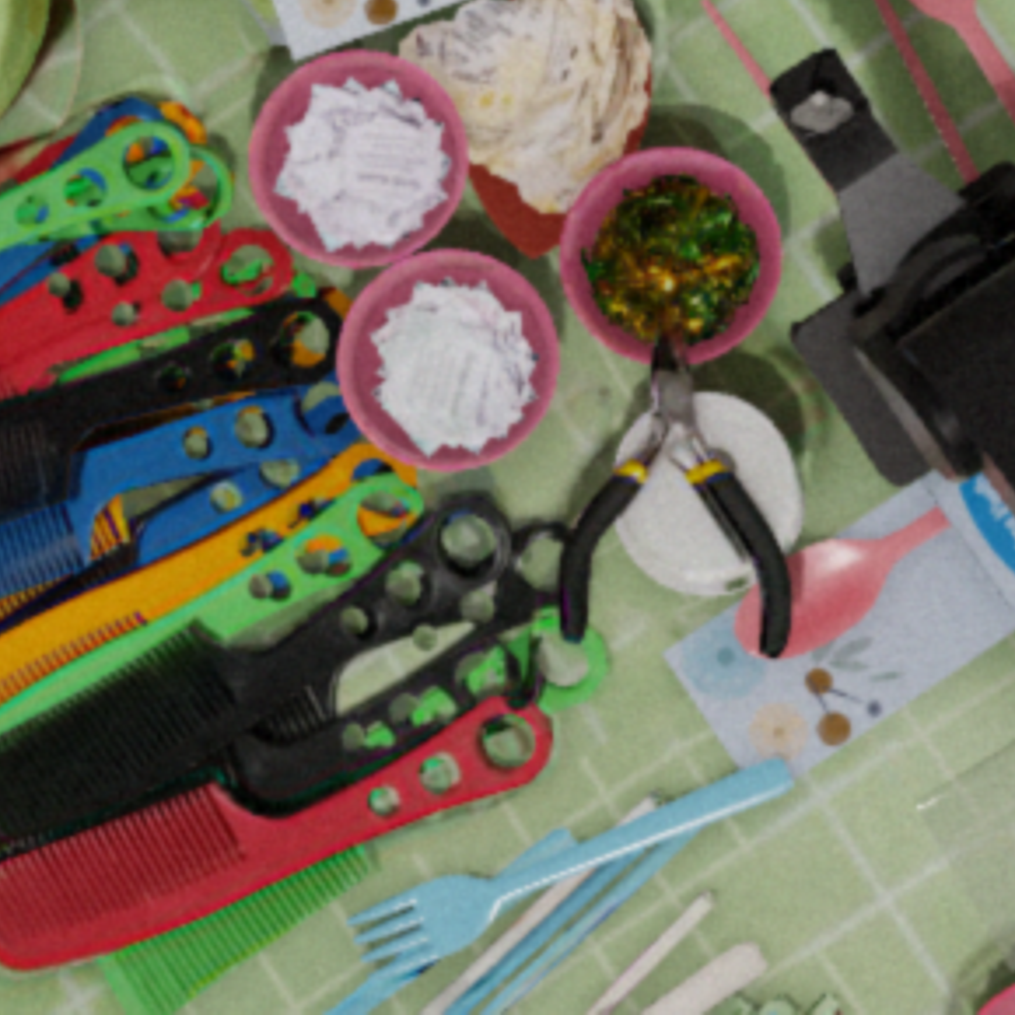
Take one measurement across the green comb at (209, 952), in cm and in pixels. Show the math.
Real size ≈ 9.0 cm
Edge pixels: (116, 994), (353, 888)
Size in the image = √((353 - 116)² + (994 - 888)²) = 260 px
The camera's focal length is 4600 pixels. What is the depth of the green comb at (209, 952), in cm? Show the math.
Depth = focal length · real size / size in the image = 4600 · 9.0 / 260 = 159.2 cm
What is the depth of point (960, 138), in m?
1.63
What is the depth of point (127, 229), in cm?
163.2
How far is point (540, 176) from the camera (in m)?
1.61
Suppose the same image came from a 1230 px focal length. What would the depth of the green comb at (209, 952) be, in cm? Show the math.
Depth = focal length · real size / size in the image = 1230 · 9.0 / 260 = 42.6 cm
